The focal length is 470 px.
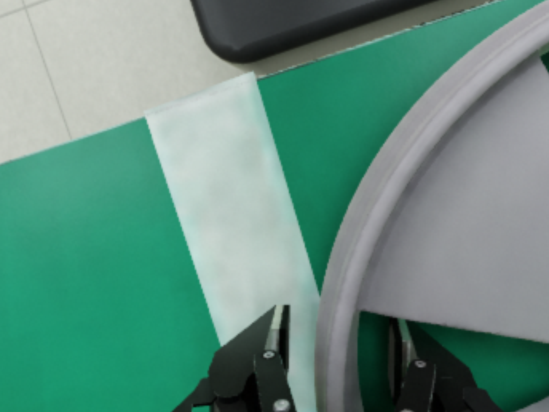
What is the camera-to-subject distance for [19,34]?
1.109 metres

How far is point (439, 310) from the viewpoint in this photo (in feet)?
0.507

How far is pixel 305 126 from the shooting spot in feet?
0.633

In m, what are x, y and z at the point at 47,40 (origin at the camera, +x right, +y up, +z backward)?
(-0.490, 0.363, -1.099)

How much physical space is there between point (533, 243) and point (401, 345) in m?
0.057

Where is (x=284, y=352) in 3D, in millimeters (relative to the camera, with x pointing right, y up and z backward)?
(5, -52, -173)

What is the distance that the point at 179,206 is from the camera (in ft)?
0.683

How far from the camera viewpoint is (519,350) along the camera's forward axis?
0.614 ft

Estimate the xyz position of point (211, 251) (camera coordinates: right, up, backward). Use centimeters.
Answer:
(-2.6, -1.9, -20.8)

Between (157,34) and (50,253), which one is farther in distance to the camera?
(157,34)

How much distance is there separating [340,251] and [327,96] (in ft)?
0.221

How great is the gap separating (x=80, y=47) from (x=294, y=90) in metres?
1.033

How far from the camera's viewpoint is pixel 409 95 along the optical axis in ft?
0.599

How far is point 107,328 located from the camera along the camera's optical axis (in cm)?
22.3

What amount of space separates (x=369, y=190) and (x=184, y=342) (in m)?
0.115

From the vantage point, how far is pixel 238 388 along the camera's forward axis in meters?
0.132

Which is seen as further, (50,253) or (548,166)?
(50,253)

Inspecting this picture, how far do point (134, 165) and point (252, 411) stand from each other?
115 millimetres

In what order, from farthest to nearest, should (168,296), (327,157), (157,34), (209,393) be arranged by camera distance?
(157,34)
(168,296)
(327,157)
(209,393)

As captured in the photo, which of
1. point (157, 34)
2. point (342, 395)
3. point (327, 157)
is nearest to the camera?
point (342, 395)

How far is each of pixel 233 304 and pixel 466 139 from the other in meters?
0.120

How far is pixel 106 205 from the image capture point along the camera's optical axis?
0.215m

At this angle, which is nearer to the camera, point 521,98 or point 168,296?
point 521,98
